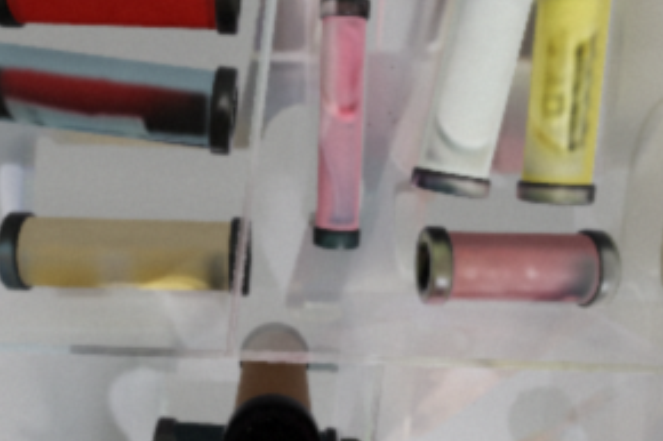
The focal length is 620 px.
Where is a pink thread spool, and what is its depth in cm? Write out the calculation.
Pixel: (524, 254)
Edges: (515, 301), (516, 233)
Size in pixels = √((516 − 515)² + (301 − 233)²) = 68 px
True size ≈ 1.6 cm
Depth = focal length × true size / size in pixels = 620 × 1.6 / 68 = 14.6 cm
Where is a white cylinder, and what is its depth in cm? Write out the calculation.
Pixel: (474, 92)
Edges: (441, 63), (511, 81)
Size in pixels = √((511 − 441)² + (81 − 63)²) = 72 px
True size ≈ 1.6 cm
Depth = focal length × true size / size in pixels = 620 × 1.6 / 72 = 13.8 cm
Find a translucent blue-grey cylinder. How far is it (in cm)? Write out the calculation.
Pixel: (190, 110)
Edges: (75, 132), (86, 52)
Size in pixels = √((86 − 75)² + (132 − 52)²) = 81 px
True size ≈ 1.8 cm
Depth = focal length × true size / size in pixels = 620 × 1.8 / 81 = 13.8 cm
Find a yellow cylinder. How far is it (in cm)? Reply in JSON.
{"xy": [568, 62], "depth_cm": 13.8}
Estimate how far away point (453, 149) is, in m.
0.140
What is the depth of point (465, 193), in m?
0.140
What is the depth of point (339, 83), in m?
0.143
